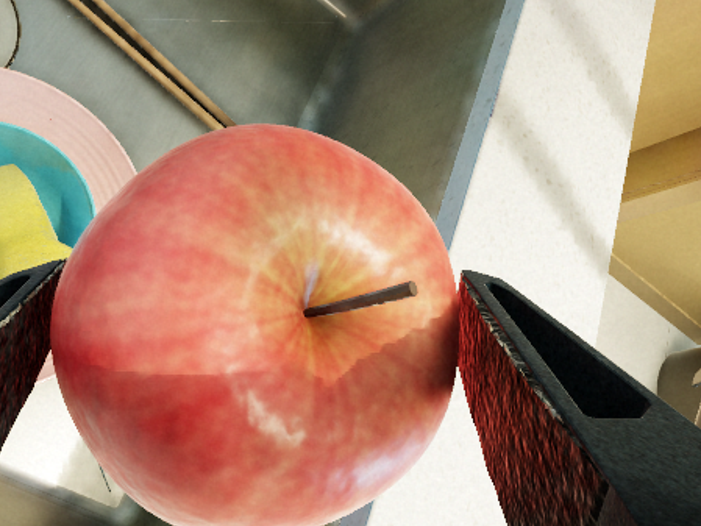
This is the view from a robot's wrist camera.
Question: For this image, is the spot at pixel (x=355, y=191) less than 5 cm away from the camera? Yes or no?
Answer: no

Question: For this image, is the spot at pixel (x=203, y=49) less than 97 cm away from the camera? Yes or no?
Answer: yes

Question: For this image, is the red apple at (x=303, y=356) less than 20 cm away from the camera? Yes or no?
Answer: yes

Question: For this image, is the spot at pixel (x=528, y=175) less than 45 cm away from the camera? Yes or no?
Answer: yes

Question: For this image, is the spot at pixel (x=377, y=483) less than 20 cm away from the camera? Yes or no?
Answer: yes

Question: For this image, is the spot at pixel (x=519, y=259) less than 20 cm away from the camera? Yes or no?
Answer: no

